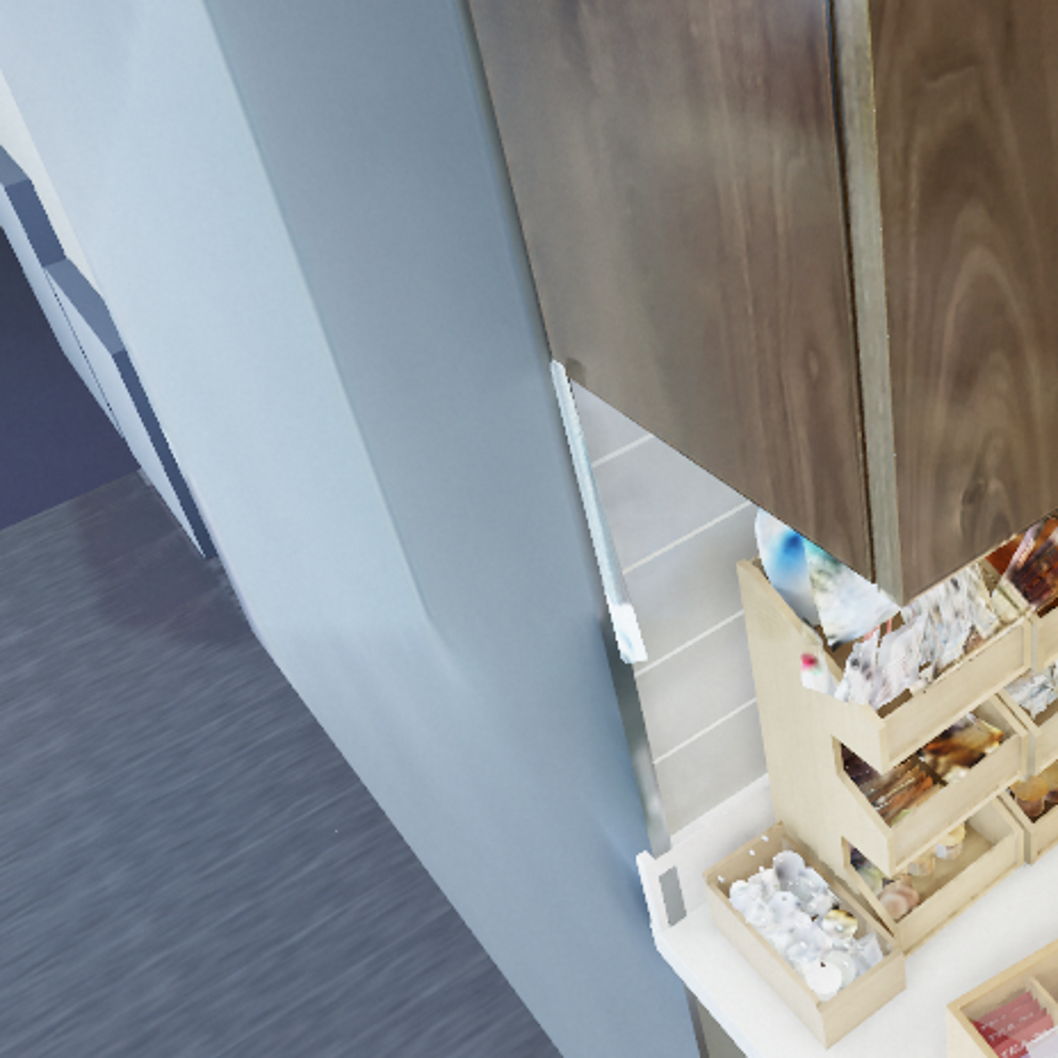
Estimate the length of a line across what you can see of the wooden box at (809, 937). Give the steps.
Actual span ≈ 18.3 cm
Edge pixels: (732, 852), (876, 1012)
Span in the image = sqrt((876 - 732)^2 + (1012 - 852)^2) = 215 px
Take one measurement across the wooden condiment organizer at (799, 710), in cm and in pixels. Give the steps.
Actual span ≈ 22.7 cm
Edge pixels: (766, 755), (1025, 762)
Span in the image = sqrt((1025 - 766)^2 + (762 - 755)^2) = 259 px
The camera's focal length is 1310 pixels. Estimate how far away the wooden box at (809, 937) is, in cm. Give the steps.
Distance = focal length * actual span / span in the image = 1310 * 18.3 / 215 = 111.5 cm
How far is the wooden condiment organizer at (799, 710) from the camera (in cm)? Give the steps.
Distance = focal length * actual span / span in the image = 1310 * 22.7 / 259 = 114.8 cm
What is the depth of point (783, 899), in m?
1.157
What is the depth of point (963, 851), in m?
1.246
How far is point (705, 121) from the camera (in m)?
0.599
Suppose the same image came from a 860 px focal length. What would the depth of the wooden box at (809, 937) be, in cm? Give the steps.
Distance = focal length * actual span / span in the image = 860 * 18.3 / 215 = 73.2 cm
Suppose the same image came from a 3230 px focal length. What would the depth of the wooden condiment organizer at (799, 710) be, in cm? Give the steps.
Distance = focal length * actual span / span in the image = 3230 * 22.7 / 259 = 283.1 cm
